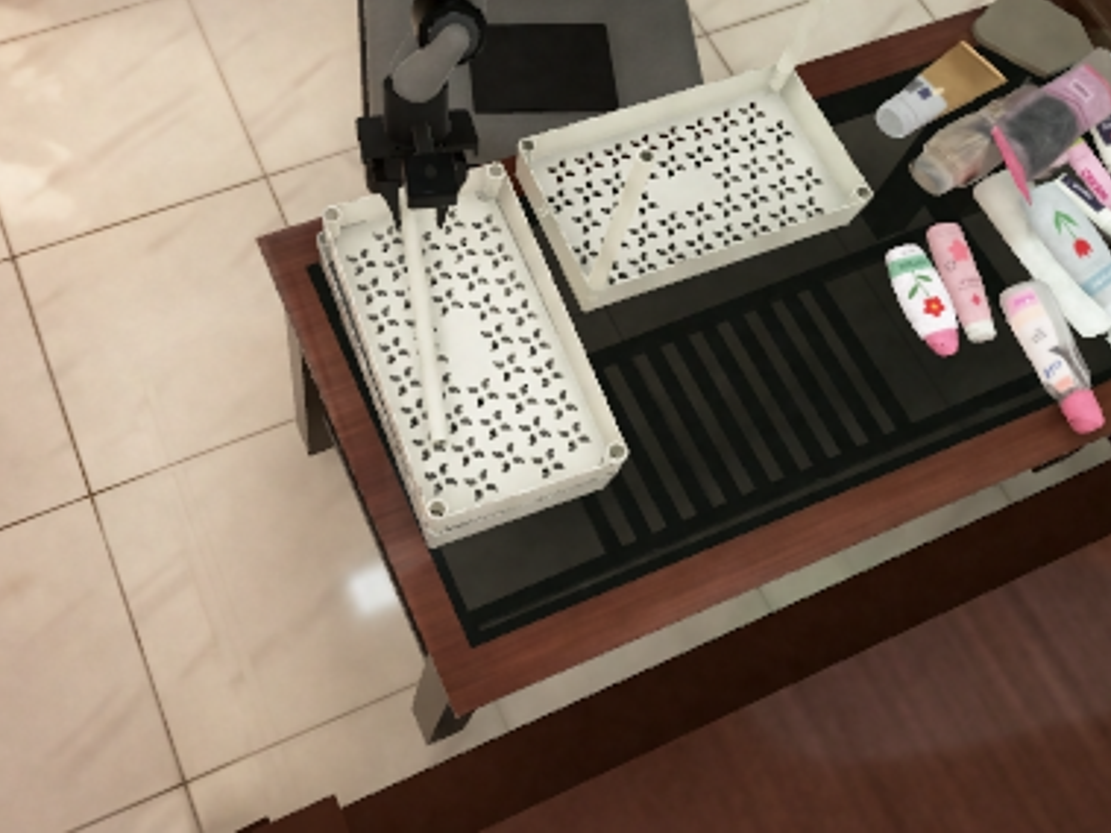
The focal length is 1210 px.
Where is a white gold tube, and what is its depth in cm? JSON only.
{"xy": [939, 98], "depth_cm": 134.5}
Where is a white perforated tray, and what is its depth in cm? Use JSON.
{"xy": [558, 230], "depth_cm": 121.6}
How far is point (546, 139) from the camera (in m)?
1.269
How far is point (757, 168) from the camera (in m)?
1.304
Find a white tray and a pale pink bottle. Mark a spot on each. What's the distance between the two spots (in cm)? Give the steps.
White tray: at (370, 382), depth ≈ 112.9 cm
Pale pink bottle: at (977, 315), depth ≈ 122.8 cm
Difference across the image ≈ 61.3 cm
Depth difference = 122.8 − 112.9 = 9.9 cm
Distance = √(difference across the image² + depth difference²) = √(61.3² + 9.9²) = 62.1 cm
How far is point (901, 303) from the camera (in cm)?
124.2
